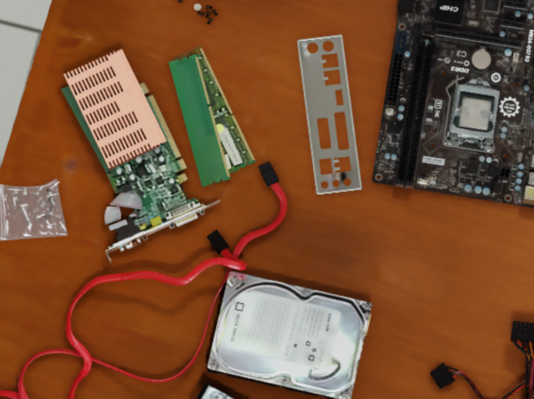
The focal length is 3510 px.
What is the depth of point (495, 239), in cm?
353.3
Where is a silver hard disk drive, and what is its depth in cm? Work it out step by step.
Location: (328, 344)
Edges: (218, 321), (360, 353)
Size in pixels = sqrt((360 - 218)**2 + (353 - 321)**2) = 146 px
True size ~ 14.5 cm
Distance from the camera = focal length * true size / size in pixels = 3510 * 14.5 / 146 = 348.6 cm
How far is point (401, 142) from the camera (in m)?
3.548
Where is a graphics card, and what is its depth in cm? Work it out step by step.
Location: (117, 120)
Edges: (78, 67), (163, 227)
Size in pixels = sqrt((163 - 78)**2 + (227 - 67)**2) = 181 px
True size ~ 18.4 cm
Distance from the camera = focal length * true size / size in pixels = 3510 * 18.4 / 181 = 356.8 cm
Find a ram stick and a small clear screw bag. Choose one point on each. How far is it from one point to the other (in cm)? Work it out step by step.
Ram stick: pixel (185, 85), depth ~ 356.1 cm
Small clear screw bag: pixel (13, 218), depth ~ 353.5 cm
Gap in the image plane ~ 22.0 cm
Depth gap = 356.1 - 353.5 = 2.6 cm
Distance = sqrt(gap in the image plane**2 + depth gap**2) = sqrt(22.0**2 + 2.6**2) = 22.2 cm
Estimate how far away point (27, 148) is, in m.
3.555
